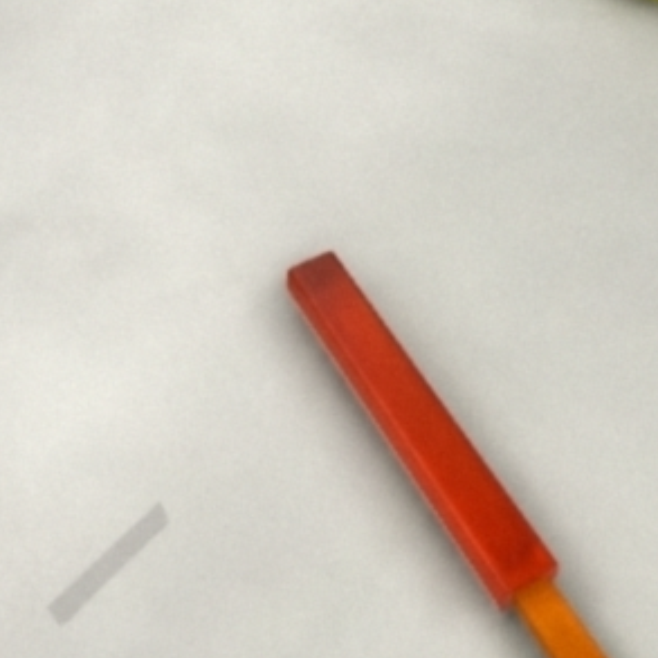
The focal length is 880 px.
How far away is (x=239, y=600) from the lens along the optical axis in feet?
0.821

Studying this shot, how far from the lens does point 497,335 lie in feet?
0.997

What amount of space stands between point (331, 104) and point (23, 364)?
166 millimetres

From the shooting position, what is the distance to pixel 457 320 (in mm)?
309

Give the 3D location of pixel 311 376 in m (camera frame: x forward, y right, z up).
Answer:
(0.299, -0.006, -0.017)

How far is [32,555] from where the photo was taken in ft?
0.866

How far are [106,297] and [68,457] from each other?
0.217ft

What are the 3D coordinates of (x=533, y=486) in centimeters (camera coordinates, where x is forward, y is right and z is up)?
(26.7, 6.3, -4.9)

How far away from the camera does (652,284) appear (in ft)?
1.029

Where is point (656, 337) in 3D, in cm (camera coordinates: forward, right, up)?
(29.9, 11.2, -0.4)

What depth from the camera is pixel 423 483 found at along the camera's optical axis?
25.7cm

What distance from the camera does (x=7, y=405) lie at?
29.9 centimetres

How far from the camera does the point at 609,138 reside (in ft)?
1.184

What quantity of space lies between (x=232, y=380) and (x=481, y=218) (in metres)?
0.114

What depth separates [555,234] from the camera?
1.086ft
